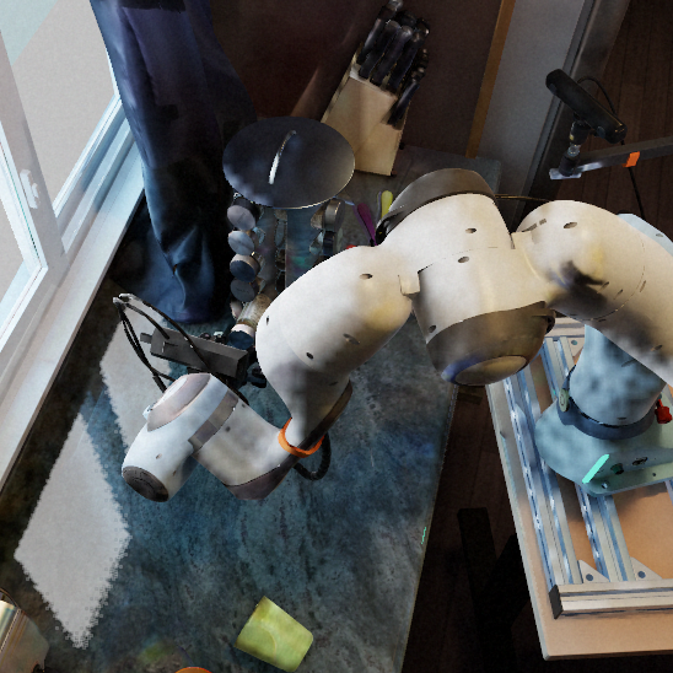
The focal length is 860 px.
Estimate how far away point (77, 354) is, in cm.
144.3
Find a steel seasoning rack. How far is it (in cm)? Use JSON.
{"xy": [300, 161], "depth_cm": 120.7}
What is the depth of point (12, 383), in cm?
131.8
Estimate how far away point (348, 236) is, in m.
1.589
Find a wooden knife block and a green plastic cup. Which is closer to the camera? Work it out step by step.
Wooden knife block: pixel (380, 113), depth ≈ 154.6 cm
Green plastic cup: pixel (283, 634), depth ≈ 112.6 cm
Compare the depths: 112.6 < 154.6
Closer to the camera: green plastic cup
